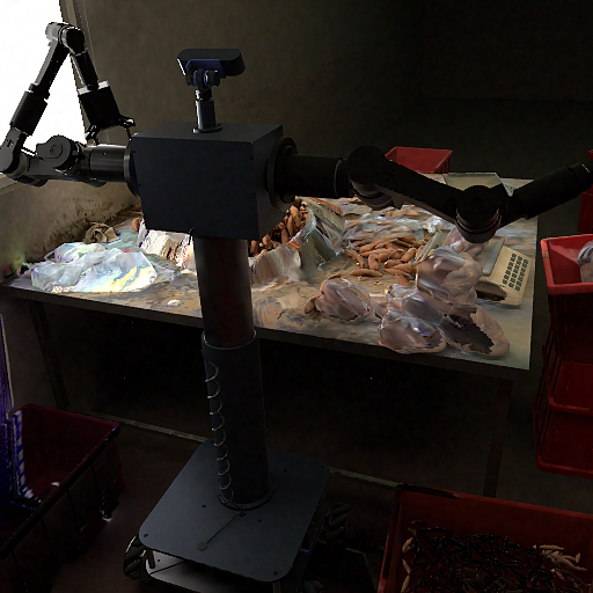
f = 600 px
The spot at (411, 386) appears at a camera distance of 2.8 m.
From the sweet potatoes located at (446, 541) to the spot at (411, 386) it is 1.1 m.
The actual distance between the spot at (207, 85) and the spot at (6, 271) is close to 1.3 m.
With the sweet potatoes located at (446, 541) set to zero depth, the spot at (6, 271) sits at 0.4 m.
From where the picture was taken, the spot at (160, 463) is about 2.4 m away.
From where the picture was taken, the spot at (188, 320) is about 1.9 m away.
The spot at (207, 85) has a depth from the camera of 1.3 m.
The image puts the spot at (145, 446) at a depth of 2.5 m.
